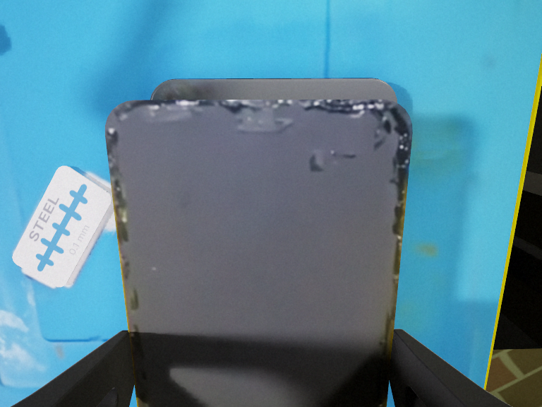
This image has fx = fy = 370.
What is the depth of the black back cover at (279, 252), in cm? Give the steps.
True size: about 7.4 cm
Edge pixels: (119, 252), (400, 252)
Size in pixels = 400 - 119 = 281 px
Depth = focal length * true size / size in pixels = 370 * 7.4 / 281 = 9.7 cm
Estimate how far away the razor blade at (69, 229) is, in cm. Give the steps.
True size: about 2.0 cm
Edge pixels: (35, 211), (89, 241)
Size in pixels = sqrt((89 - 35)^2 + (241 - 211)^2) = 62 px
Depth = focal length * true size / size in pixels = 370 * 2.0 / 62 = 11.9 cm
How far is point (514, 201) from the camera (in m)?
0.13
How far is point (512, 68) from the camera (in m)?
0.12
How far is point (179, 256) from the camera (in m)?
0.10
